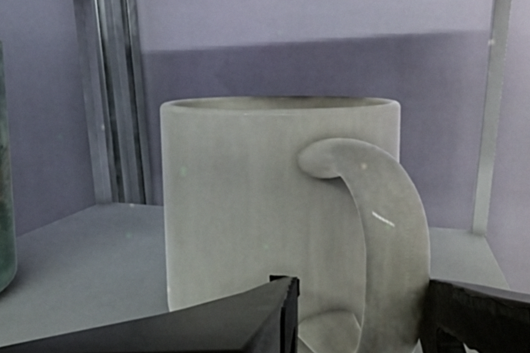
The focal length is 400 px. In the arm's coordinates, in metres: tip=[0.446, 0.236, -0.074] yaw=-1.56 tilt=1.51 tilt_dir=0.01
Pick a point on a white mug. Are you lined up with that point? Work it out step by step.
White mug: pixel (298, 158)
Spot straight below the gripper: (357, 350)
Error right in the image ≈ -0.015 m
Error up in the image ≈ 0.027 m
Image right, in the arm's axes = (cos(yaw), sin(yaw)) = (cos(-1.56), sin(-1.56)) = (0.011, -1.000)
Image up, in the arm's axes = (-sin(yaw), cos(yaw)) = (1.000, 0.011)
Move = error right * image right + error up * image up = -0.015 * (0.011, -1.000) + 0.027 * (1.000, 0.011) = (0.027, 0.015) m
New position = tip + move = (0.446, 0.236) + (0.027, 0.015) = (0.473, 0.251) m
Distance to move = sqrt(0.027^2 + 0.015^2) = 0.031 m
Lined up (within 0.02 m)? 0.031 >= 0.02, so no
